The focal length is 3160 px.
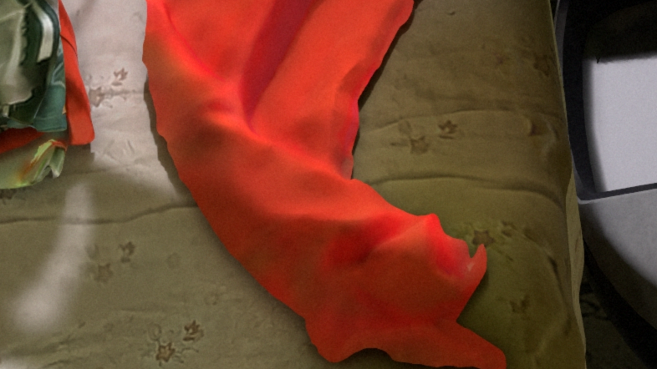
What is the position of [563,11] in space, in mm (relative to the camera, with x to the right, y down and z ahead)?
(219, -162, 2947)

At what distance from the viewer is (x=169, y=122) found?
2.398 metres

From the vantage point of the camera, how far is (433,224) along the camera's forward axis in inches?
91.01

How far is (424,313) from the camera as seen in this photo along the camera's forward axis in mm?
2278

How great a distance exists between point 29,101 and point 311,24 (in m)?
0.226

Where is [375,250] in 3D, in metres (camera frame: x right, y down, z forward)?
(0.034, 0.048, 2.299)

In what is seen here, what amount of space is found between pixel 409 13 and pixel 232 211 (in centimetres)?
21.8

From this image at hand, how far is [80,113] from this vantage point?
2.401 meters

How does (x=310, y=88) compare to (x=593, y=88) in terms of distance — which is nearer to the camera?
(x=310, y=88)

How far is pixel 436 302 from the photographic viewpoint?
228.4cm

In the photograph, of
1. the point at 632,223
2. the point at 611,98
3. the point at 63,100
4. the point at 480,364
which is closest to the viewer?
the point at 480,364

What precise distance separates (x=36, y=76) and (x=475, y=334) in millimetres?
402

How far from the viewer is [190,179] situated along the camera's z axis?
2.376 meters

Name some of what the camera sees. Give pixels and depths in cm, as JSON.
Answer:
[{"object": "crumpled red fabric", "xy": [276, 53], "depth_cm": 242.4}]

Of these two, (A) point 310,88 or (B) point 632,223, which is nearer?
(A) point 310,88

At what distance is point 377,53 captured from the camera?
2.412m

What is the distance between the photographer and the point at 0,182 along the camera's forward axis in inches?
94.75

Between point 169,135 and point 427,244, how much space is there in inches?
9.05
